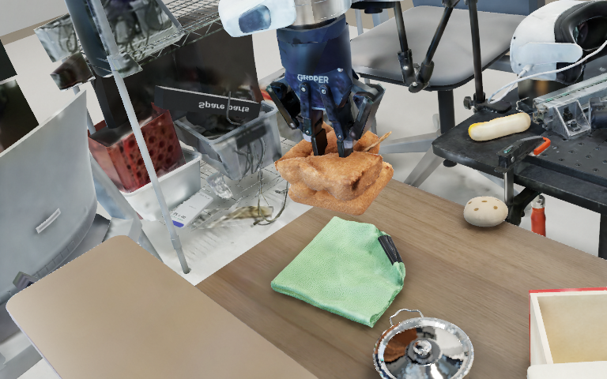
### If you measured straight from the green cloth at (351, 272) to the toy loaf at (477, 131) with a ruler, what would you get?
around 350 millimetres

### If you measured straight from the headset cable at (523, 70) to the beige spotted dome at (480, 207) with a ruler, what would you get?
around 271 millimetres

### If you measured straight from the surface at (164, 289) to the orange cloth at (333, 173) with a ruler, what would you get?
around 215 millimetres

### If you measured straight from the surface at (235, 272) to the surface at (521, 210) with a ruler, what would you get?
around 430 millimetres

